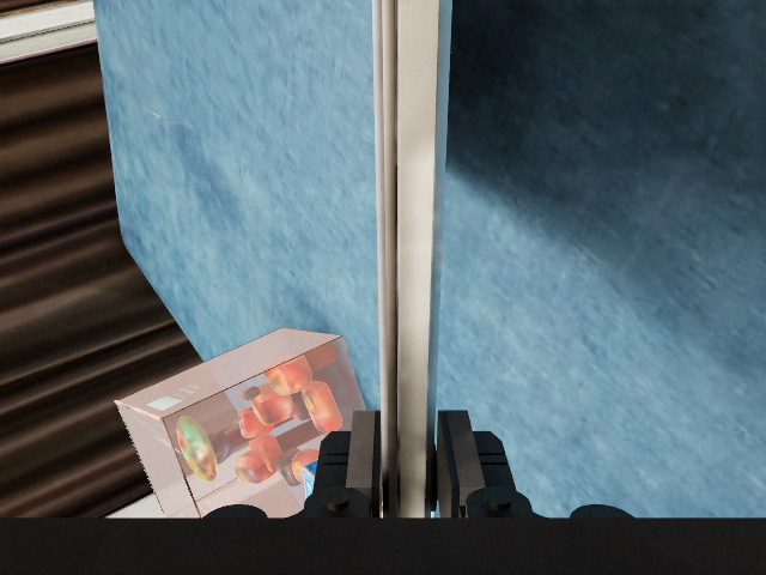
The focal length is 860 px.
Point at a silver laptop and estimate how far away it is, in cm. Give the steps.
Position in the image: (401, 273)
Endpoints: (377, 258), (441, 258)
Size in pixels = 441 - 377 = 64 px
Real size ≈ 1.1 cm
Depth = focal length · real size / size in pixels = 860 · 1.1 / 64 = 14.8 cm
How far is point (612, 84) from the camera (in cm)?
25.8
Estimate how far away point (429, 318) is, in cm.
14.3
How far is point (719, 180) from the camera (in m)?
0.238
